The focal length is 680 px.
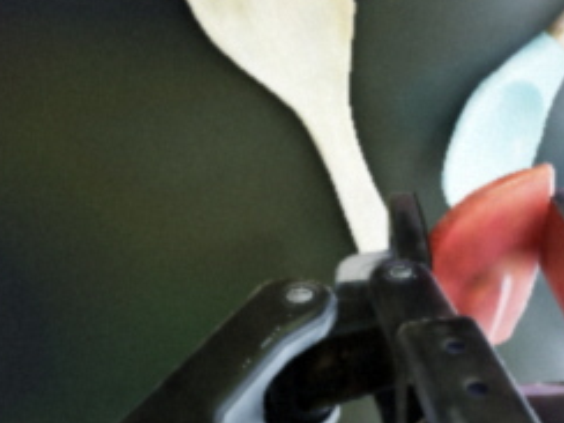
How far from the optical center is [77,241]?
33.4 centimetres

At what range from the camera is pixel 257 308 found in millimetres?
116

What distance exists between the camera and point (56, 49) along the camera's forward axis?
27.1cm

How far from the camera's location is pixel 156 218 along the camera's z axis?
0.336 m

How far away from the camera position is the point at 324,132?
317mm

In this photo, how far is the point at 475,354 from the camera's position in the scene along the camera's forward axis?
0.092 meters

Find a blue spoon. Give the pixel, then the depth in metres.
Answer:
(484, 149), 0.335 metres

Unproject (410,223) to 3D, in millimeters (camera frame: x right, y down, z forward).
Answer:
(29, 2, 146)

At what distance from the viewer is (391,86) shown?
0.316 m

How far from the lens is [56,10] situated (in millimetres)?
261

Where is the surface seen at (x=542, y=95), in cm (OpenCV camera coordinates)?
(13.4, -5.9, 32.6)
